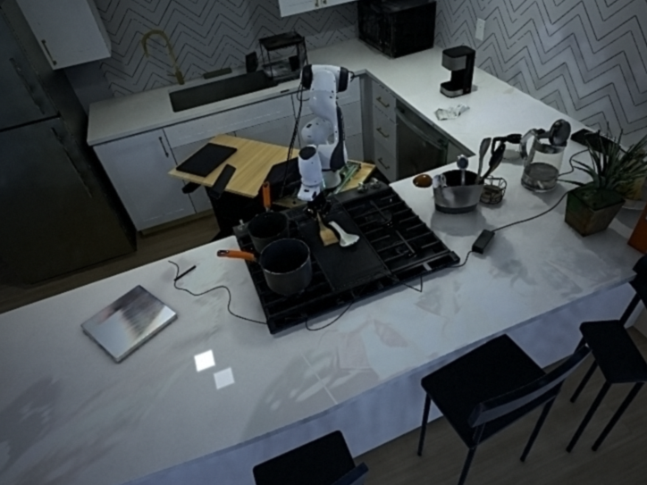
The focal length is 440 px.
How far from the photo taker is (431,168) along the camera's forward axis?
277.2cm

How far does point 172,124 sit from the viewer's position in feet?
9.743

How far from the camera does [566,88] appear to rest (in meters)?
2.354

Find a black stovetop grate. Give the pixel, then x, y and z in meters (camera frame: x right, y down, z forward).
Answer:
(410,219), at (0.373, -0.099, 1.877)

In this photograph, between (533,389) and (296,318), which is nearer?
(533,389)

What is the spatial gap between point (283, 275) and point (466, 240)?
77.1cm

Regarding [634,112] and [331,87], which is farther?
[634,112]

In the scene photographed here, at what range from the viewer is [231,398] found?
1.391m

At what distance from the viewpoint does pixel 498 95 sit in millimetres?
2663

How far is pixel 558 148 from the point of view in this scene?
5.931ft

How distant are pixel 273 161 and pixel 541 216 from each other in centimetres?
159.4

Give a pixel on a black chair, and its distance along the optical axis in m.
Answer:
(631, 365), 1.587 m

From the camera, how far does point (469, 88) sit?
269.2 centimetres

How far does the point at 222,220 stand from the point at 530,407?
2287 mm

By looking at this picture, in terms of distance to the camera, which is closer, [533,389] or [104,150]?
[533,389]

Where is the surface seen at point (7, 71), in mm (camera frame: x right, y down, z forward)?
(-1681, -912, 2327)

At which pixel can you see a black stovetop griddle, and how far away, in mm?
(349, 265), 1720 mm

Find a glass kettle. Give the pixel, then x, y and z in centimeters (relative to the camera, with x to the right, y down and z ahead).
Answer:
(543,154), at (92.7, -37.2, 184.2)

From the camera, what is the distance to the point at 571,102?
235.0 centimetres

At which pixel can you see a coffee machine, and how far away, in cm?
(465, 66), 258.1 cm

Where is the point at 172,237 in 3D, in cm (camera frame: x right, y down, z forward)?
(-119.8, -4.2, 345.9)

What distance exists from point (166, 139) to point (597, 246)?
8.557 ft
